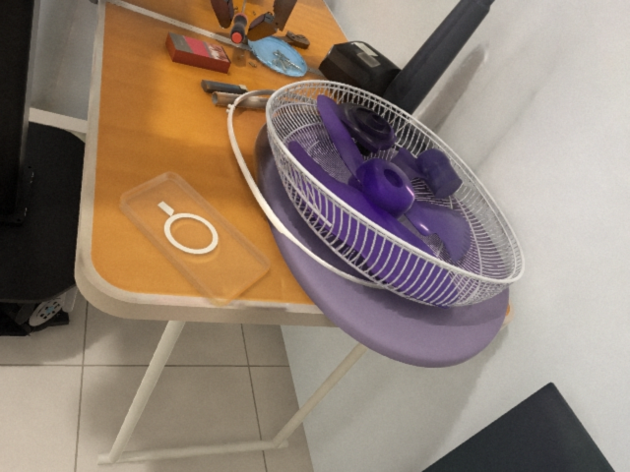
How far is the surface at [492, 27] from me, looking through this camera?
a. 84.9 cm
b. 32.3 cm
c. 52.4 cm
Answer: a
The red cigarette pack near [176, 50] — depth?
a. 35.1 cm
b. 73.6 cm
Answer: b
Is the purple cylinder near [438, 171] in front of the clear phone case near [172, 212], as seen from the camera?
a. No
b. Yes
Answer: a
how far away is the purple cylinder near [438, 171] from the white fan guard near [272, 134]
a. 96.6 cm
b. 19.1 cm
c. 56.3 cm
d. 32.8 cm
Answer: d
Report the depth value at the surface at [250, 153].
a. 126.1 cm
b. 67.2 cm
Answer: b
what depth is the long screwdriver near [242, 23] at
a. 159.1 cm
b. 85.0 cm
Answer: b
i need the depth for the white fan guard near [272, 134]
a. 26.7 cm
b. 55.2 cm
Answer: b
Camera-wise, the surface at [87, 352] or the surface at [77, 84], which is closer?
a. the surface at [87, 352]
b. the surface at [77, 84]
Answer: a
